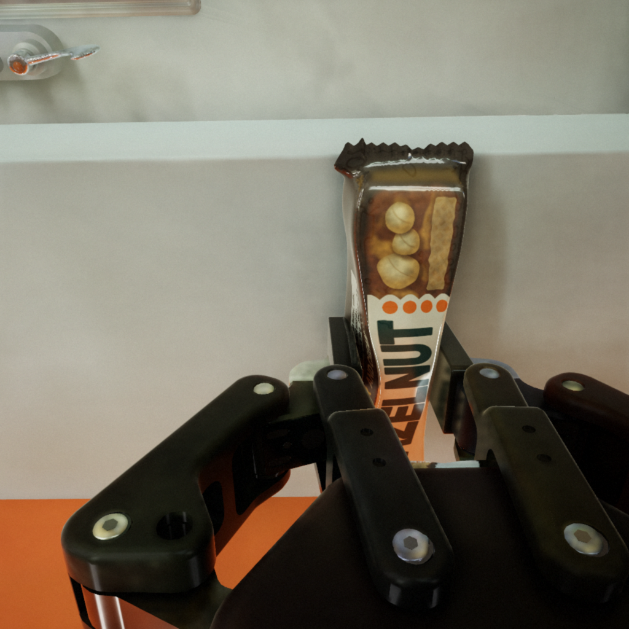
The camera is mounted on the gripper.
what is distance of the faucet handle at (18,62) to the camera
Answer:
about 540mm
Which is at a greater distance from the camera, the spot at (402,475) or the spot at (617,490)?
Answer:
the spot at (617,490)
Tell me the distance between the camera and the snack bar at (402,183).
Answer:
about 127mm
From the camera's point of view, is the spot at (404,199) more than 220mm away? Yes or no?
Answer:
no
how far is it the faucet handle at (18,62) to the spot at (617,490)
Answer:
about 644mm
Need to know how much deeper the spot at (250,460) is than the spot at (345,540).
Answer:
about 41mm
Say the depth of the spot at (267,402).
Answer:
about 117mm
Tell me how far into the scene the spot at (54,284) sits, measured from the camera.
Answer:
about 174mm
